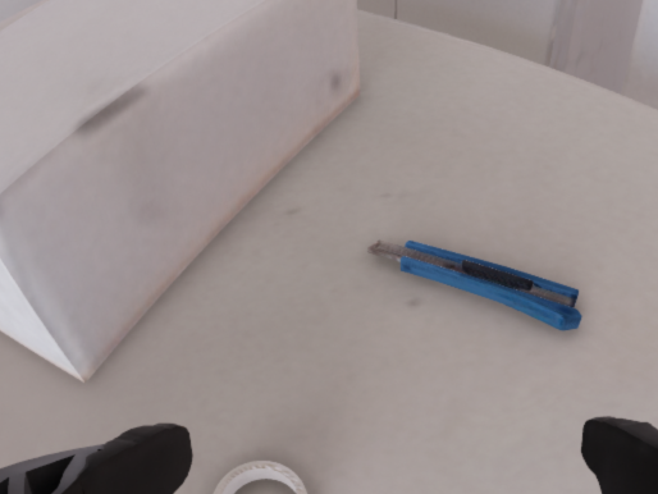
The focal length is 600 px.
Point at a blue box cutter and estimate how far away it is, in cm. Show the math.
Pixel: (526, 294)
Edge pixels: (372, 244), (581, 313)
Size in pixels = √((581 − 372)² + (313 − 244)²) = 220 px
Real size ≈ 13.1 cm
Distance = focal length × real size / size in pixels = 600 × 13.1 / 220 = 35.7 cm
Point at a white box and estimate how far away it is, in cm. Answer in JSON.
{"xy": [114, 76], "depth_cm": 27.9}
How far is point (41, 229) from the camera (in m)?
0.247
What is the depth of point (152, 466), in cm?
9.8
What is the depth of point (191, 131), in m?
0.323
